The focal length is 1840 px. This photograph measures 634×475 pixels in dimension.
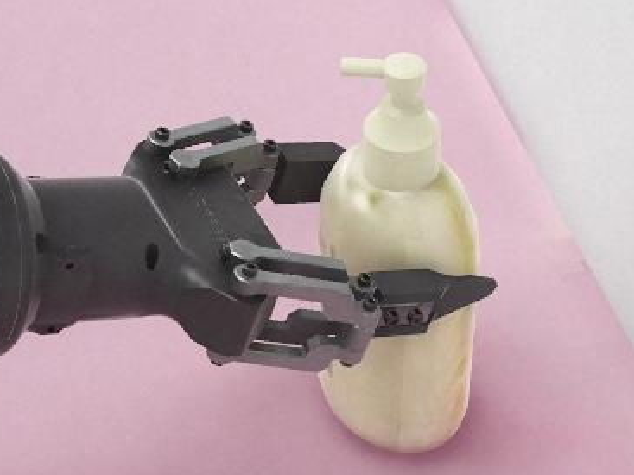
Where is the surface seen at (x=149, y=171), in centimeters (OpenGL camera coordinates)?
(-6.0, 2.3, -65.3)

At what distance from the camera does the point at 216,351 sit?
0.62 metres

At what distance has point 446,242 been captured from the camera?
66.0 cm

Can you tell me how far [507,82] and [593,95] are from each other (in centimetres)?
11.3

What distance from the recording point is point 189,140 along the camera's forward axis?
0.67m

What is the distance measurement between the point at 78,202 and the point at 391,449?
0.629 ft

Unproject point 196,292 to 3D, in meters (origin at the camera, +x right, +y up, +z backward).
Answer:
(-0.040, -0.018, -0.614)

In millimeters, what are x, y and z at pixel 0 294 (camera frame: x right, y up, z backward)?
(-98, -18, -575)

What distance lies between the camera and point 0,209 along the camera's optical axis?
1.890 feet

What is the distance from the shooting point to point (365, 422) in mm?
724

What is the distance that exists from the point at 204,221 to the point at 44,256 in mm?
70

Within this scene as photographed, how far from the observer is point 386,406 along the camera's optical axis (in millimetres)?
712

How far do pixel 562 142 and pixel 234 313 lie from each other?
0.837 feet

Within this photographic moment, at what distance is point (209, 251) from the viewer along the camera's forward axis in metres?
0.63

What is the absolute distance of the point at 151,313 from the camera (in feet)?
2.06

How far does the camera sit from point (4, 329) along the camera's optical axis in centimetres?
58.3
